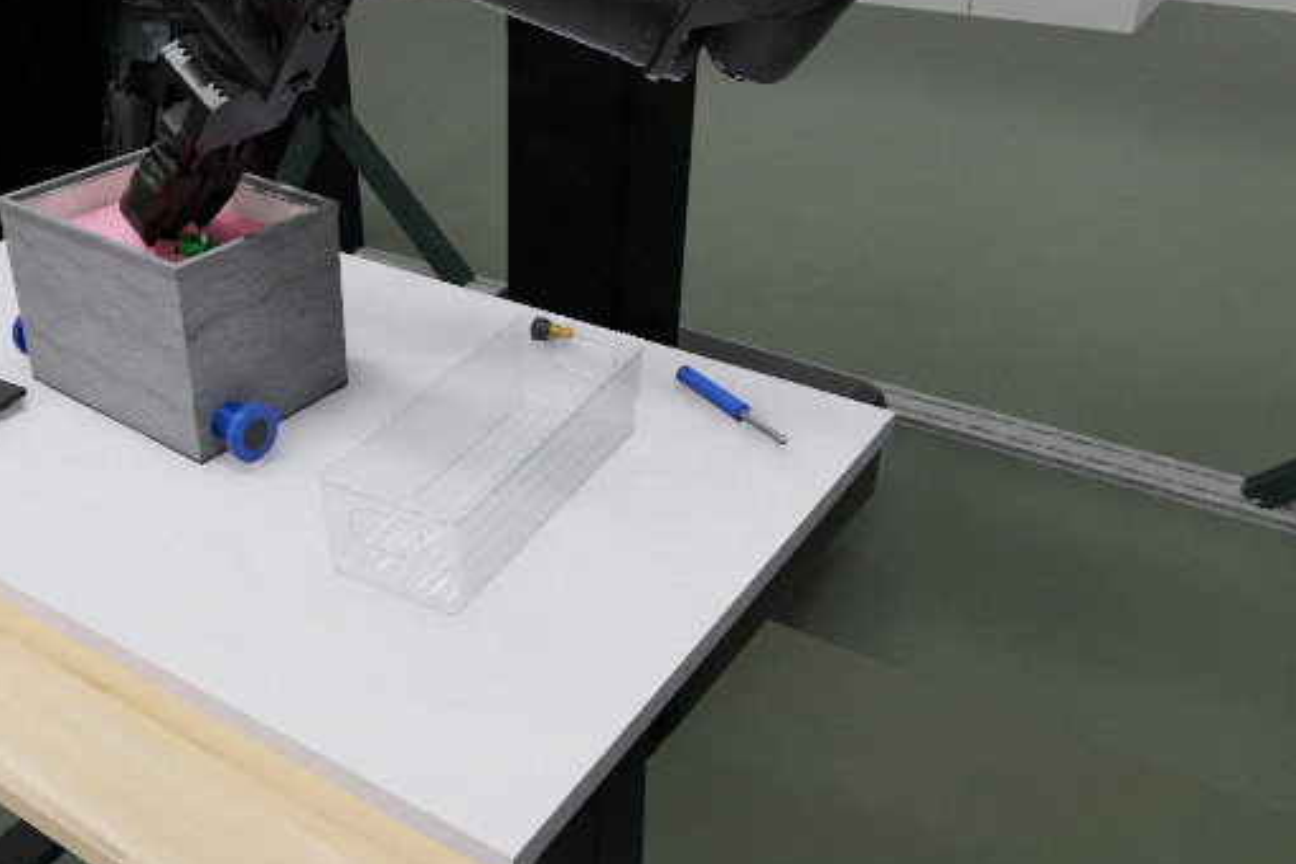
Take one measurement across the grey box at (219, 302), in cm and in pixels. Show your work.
Physical span ≈ 24.9 cm
Edges: (17, 316), (342, 295)
Apparent span = √((342 - 17)² + (316 - 295)²) = 326 px
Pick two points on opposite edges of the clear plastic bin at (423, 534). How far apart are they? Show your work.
Physical span ≈ 11.8 cm
Edges: (422, 388), (551, 518)
Apparent span = √((551 - 422)² + (518 - 388)²) = 183 px
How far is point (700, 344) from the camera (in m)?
1.725
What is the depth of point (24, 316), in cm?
99.8
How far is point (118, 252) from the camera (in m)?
0.878
